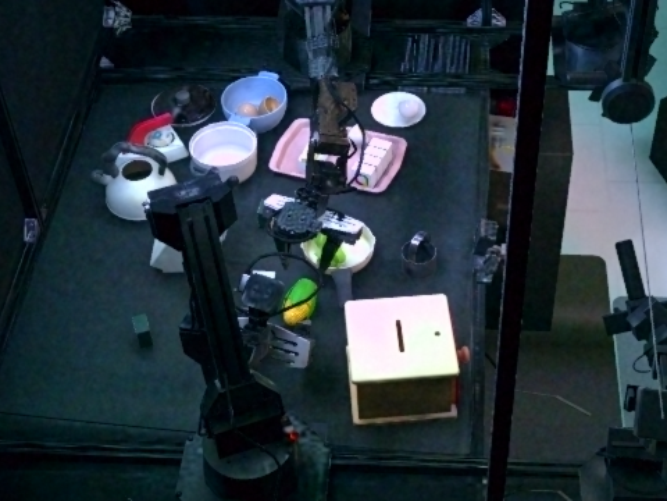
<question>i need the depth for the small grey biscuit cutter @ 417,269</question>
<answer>1.89 m</answer>
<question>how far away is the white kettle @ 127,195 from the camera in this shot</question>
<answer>2.00 m</answer>
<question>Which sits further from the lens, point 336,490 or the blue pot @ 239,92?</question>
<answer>The blue pot @ 239,92</answer>
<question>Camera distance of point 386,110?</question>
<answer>2.20 m</answer>
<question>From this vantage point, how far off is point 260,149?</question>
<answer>2.14 m</answer>
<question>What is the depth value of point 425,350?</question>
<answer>1.66 m</answer>
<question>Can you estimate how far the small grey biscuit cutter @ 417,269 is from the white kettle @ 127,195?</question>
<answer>0.50 m</answer>
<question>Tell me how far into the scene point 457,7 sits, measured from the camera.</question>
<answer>2.38 m</answer>
